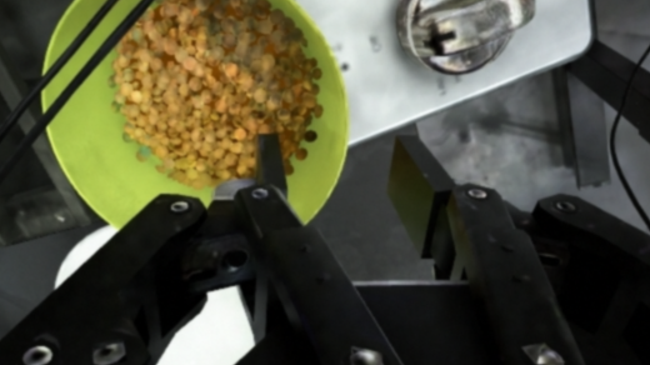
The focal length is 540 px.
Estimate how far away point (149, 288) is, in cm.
10.4
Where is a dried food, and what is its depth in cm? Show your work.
Position in the image: (219, 93)
Opposite edges: (171, 78), (245, 119)
Span in the image = sqrt((245 - 171)^2 + (119 - 78)^2) = 85 px
Actual span ≈ 3.8 cm
Distance = focal length * actual span / span in the image = 540 * 3.8 / 85 = 24.1 cm
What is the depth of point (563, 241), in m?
0.12
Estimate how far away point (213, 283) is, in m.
0.12
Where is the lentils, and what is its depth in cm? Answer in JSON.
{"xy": [221, 26], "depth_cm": 21.9}
